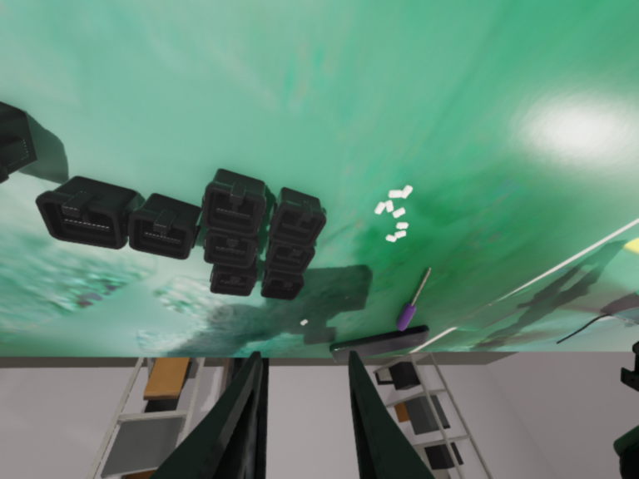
- depth reading for the small black open box at (293, 256): 15.0 cm
- the surface at (229, 184) compared to the black phone at (389, 343), nearer: the surface at (229, 184)
- the purple handled screwdriver at (407, 316) vs the surface at (260, 471) nearer: the purple handled screwdriver at (407, 316)
- est. distance the purple handled screwdriver at (407, 316) to the small black open box at (293, 256): 19.9 cm
